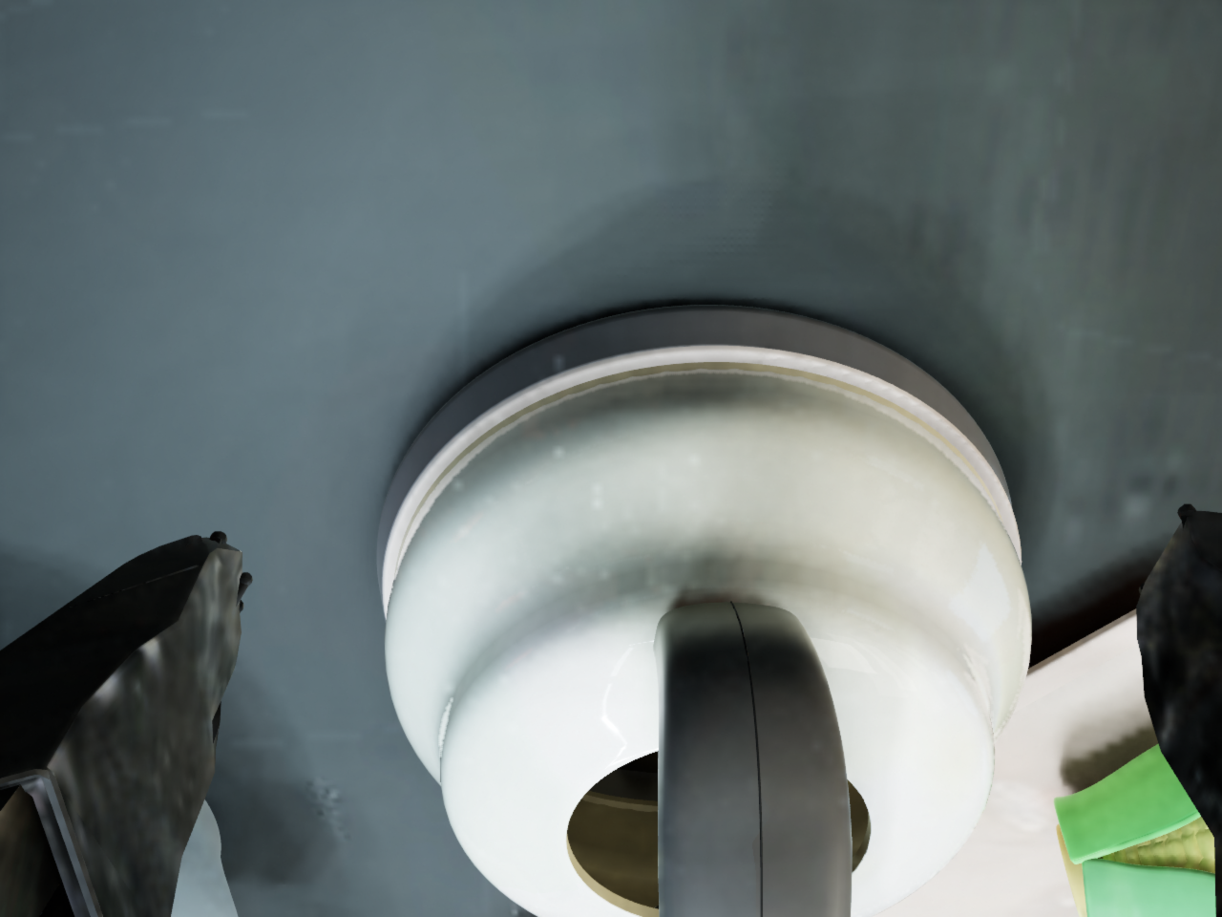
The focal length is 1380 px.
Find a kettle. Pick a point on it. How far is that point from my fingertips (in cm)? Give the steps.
Where the fingertips would meet: pixel (689, 582), depth ~ 9.8 cm
Kettle: pixel (794, 618), depth ~ 20.5 cm
Forward = object depth - fingertip depth = 20.5 - 9.8 = 10.7 cm
Right of the fingertips ~ 2.2 cm
Down from the fingertips ~ 1.5 cm
Distance = sqrt(forward**2 + right**2 + down**2) = sqrt(10.7**2 + 2.2**2 + 1.5**2) = 11.0 cm
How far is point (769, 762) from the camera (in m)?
0.18
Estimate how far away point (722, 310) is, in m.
0.24
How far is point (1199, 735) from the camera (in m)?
0.09
